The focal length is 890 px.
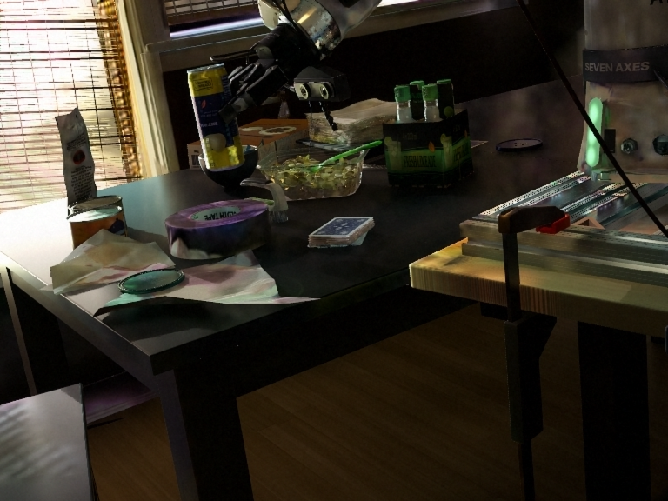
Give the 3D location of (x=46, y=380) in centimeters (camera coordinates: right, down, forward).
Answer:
(-56.2, 25.4, 174.4)

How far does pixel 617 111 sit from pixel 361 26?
6.189 ft

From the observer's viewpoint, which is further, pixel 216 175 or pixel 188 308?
pixel 216 175

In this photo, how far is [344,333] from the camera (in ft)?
3.781

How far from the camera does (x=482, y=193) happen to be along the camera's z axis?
1.427m

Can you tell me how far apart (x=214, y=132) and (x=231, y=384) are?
38.6 cm

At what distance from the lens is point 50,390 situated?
5.745ft

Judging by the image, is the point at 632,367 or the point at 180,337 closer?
the point at 180,337

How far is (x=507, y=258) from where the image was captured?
33.25 inches

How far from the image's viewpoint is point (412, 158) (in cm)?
150.2

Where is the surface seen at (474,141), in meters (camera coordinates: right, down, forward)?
(0.289, -0.225, 1.837)

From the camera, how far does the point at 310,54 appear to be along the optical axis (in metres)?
1.308

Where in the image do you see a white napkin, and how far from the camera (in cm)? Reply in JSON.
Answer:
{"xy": [210, 283], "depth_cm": 115.8}

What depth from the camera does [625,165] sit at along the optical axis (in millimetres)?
1003

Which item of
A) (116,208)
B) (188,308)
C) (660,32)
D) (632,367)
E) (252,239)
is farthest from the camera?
(116,208)

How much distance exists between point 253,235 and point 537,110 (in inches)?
41.65

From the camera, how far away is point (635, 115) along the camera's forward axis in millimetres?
979

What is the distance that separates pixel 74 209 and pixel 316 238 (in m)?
0.425
